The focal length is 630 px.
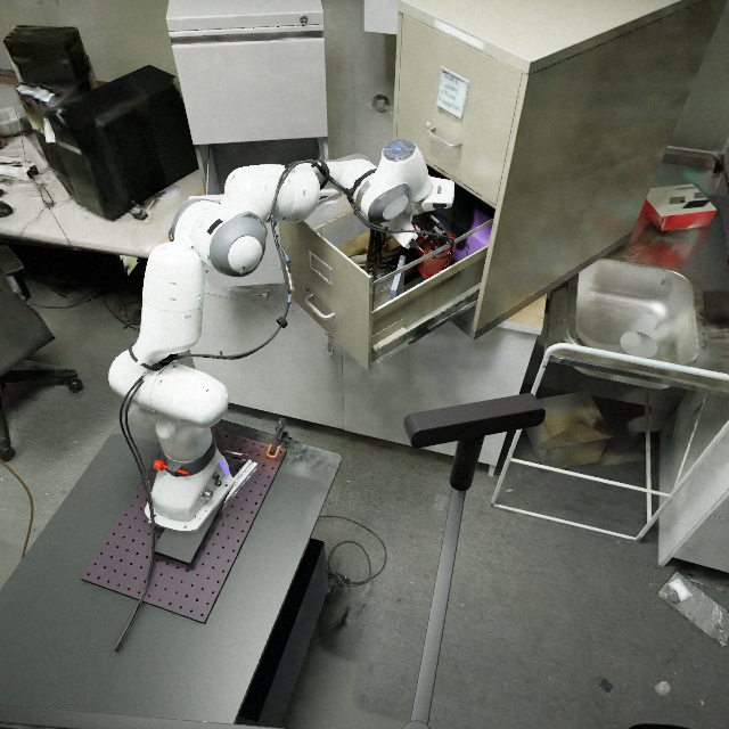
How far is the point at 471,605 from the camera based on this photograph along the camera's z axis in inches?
85.57

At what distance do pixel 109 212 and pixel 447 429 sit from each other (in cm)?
201.7

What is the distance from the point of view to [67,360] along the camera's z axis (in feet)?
9.418

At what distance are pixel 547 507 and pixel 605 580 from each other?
0.322 meters

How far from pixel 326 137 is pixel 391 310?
2.185 ft

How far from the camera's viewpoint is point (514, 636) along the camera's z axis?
2109mm

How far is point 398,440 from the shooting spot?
2456mm

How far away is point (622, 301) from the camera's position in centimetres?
208.0

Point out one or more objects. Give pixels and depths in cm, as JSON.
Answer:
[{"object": "computer", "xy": [139, 122], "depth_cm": 226.0}, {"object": "flat box", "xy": [662, 203], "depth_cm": 209.2}, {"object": "plastic bag", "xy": [693, 603], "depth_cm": 218.0}]

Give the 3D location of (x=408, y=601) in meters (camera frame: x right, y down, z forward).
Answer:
(0.152, 0.821, 2.179)

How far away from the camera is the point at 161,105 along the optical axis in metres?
2.297

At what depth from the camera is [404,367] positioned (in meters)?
2.120

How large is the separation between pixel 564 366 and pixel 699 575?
3.329 feet

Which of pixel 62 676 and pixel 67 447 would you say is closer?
pixel 62 676

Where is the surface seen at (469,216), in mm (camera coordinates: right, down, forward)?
(285, -399, 1703)

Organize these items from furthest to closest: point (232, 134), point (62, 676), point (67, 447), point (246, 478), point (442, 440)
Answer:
point (67, 447) → point (232, 134) → point (246, 478) → point (62, 676) → point (442, 440)

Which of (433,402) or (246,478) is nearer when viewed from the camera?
(246,478)

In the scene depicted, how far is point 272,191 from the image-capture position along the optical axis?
1164mm
